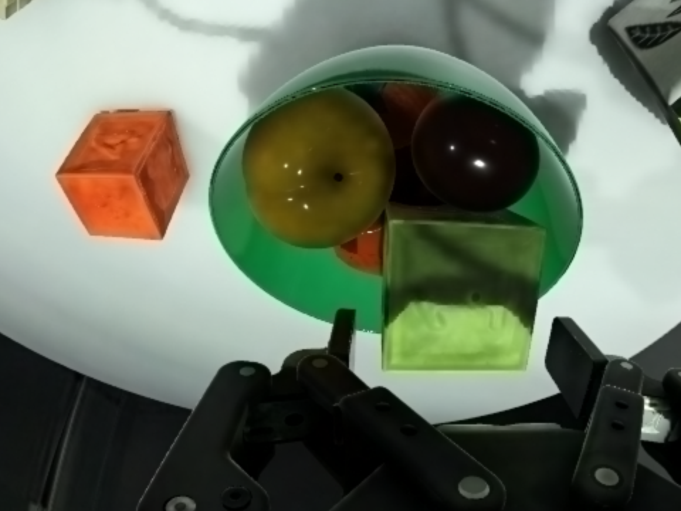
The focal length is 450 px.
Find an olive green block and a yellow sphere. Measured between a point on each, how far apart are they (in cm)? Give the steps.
Olive green block: pixel (457, 260), depth ≈ 14.6 cm
Yellow sphere: pixel (311, 168), depth ≈ 14.0 cm
Difference across the image ≈ 5.6 cm
Depth difference = 14.6 − 14.0 = 0.6 cm
Total distance = √(difference across the image² + depth difference²) = √(5.6² + 0.6²) = 5.6 cm
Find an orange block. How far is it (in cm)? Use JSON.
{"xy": [121, 190], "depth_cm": 21.0}
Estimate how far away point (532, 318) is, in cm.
14.7
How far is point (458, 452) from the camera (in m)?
0.079
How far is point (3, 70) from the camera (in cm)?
19.3
